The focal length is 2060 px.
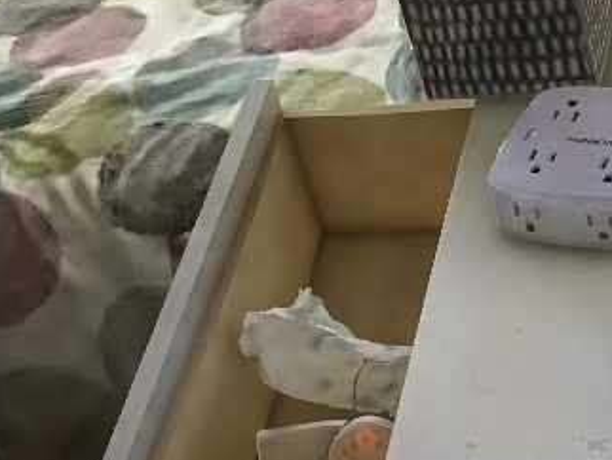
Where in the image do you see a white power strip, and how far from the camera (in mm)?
[569,135], 1210 mm

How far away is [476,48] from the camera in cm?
130.3

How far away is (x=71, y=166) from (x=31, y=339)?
160 millimetres

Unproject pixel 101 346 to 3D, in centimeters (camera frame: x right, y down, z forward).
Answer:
(-18.2, 10.4, 184.5)

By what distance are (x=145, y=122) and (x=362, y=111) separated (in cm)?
44.3

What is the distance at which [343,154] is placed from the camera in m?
1.505

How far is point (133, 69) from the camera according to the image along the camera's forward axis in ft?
6.352

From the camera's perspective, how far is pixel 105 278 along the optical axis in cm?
183.5

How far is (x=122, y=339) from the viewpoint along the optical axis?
1.834m

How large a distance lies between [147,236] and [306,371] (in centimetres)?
50.0

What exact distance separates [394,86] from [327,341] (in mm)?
490

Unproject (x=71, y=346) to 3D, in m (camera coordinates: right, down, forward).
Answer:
(-0.211, 0.105, 1.858)

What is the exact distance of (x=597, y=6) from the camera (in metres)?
1.309

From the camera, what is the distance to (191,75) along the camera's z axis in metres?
1.917

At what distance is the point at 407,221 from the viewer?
60.30 inches

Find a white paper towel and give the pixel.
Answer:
[329,375]
